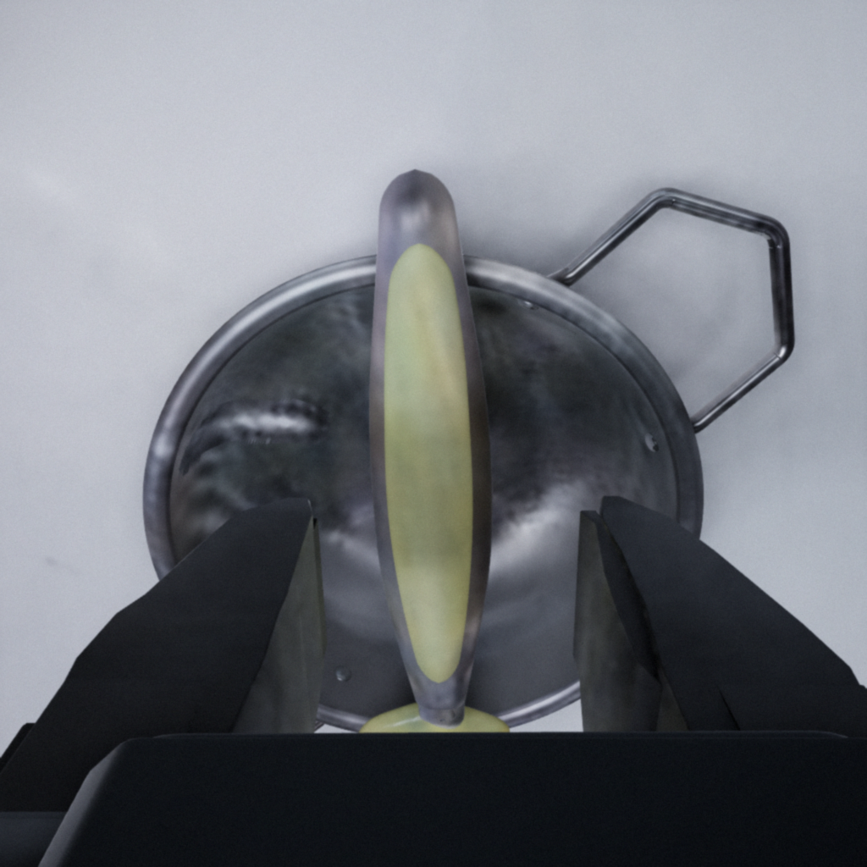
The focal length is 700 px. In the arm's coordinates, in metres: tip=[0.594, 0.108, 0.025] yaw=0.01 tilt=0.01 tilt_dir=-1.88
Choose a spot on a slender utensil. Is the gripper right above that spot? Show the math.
Slender utensil: pixel (438, 361)
Spot straight below the gripper: (447, 504)
Gap right in the image ≈ -0.002 m
Gap up in the image ≈ 0.024 m
Image right, in the arm's axes = (cos(yaw), sin(yaw)) = (cos(0.01), sin(0.01)) = (1.000, 0.010)
Image up, in the arm's axes = (-sin(yaw), cos(yaw)) = (-0.010, 1.000)
Move = gap right × image right + gap up × image up = -0.002 × (1.000, 0.010) + 0.024 × (-0.010, 1.000) = (-0.002, 0.024) m
New position = tip + move = (0.594, 0.108) + (-0.002, 0.024) = (0.592, 0.132) m
Distance to move = √((-0.002)² + 0.024²) = 0.024 m
Lined up (within 0.02 m)? 0.024 ≥ 0.02, so no
